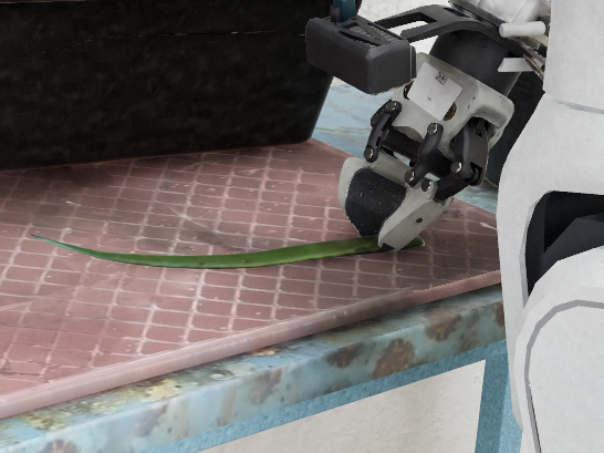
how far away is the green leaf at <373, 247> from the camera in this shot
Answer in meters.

1.33

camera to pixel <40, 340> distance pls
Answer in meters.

1.16

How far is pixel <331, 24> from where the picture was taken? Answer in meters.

1.25

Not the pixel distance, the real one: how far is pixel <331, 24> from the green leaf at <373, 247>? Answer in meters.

0.16

